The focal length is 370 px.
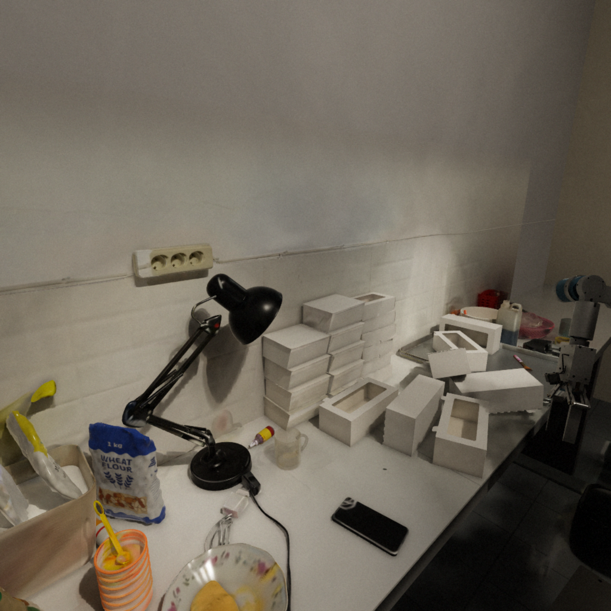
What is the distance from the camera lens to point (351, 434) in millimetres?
1049

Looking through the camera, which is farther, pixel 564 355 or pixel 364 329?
pixel 364 329

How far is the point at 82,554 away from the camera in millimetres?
713

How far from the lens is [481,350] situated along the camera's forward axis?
149.3 centimetres

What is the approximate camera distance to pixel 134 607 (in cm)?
62.3

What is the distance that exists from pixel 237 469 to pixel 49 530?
39.7 cm

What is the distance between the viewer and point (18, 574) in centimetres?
64.2

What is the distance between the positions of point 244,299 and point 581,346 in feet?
2.50

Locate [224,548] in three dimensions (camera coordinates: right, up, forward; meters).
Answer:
(-0.158, -0.470, 0.719)

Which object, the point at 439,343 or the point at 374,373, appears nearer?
the point at 374,373

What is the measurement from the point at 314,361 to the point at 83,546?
679 mm

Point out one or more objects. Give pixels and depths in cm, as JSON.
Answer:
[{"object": "black desk lamp", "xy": [206, 471], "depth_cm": 92.9}, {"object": "flour bag", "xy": [134, 486], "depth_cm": 77.4}, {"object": "white window box", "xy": [467, 426], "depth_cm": 101.8}]

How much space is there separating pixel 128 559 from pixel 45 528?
0.513 feet

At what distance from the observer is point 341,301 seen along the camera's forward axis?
4.050 feet

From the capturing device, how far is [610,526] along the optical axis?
5.022 feet

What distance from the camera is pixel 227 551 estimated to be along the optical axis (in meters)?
0.72

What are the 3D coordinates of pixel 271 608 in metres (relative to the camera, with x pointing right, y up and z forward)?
(-0.058, -0.513, 0.629)

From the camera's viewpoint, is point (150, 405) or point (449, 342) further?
point (449, 342)
